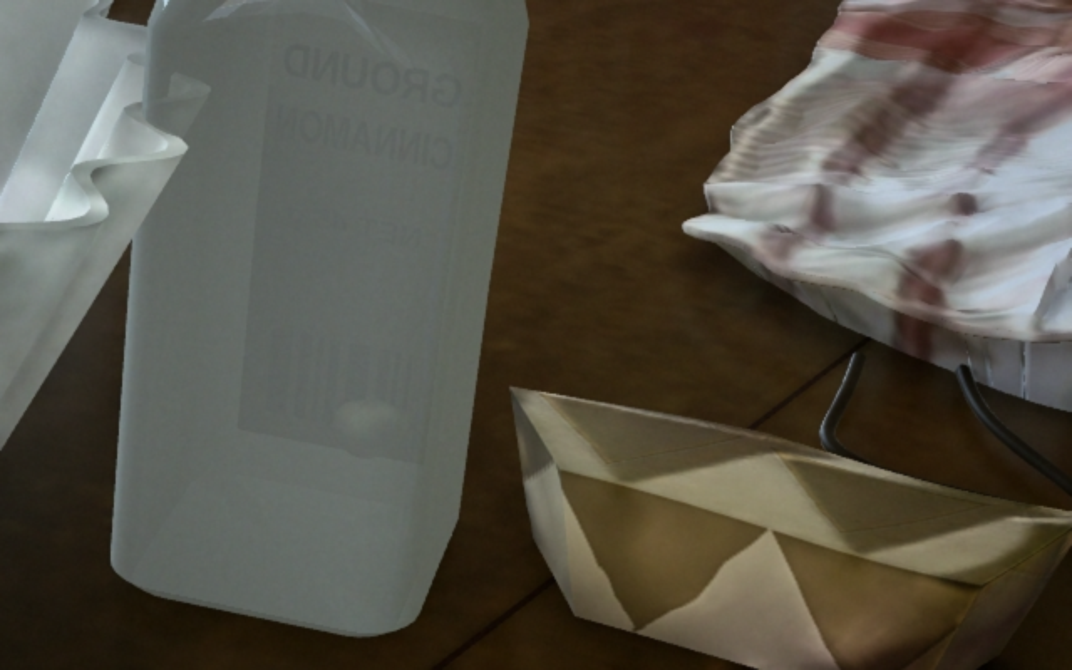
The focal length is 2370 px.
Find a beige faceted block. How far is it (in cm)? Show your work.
Pixel: (675, 572)
Edges: (524, 489), (1023, 618)
Size in pixels = √((1023 - 524)² + (618 - 489)²) = 515 px
Actual size ≈ 7.2 cm
Depth = focal length × actual size / size in pixels = 2370 × 7.2 / 515 = 33.1 cm
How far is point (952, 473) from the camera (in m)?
0.393
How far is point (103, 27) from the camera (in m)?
0.332
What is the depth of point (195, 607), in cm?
32.5
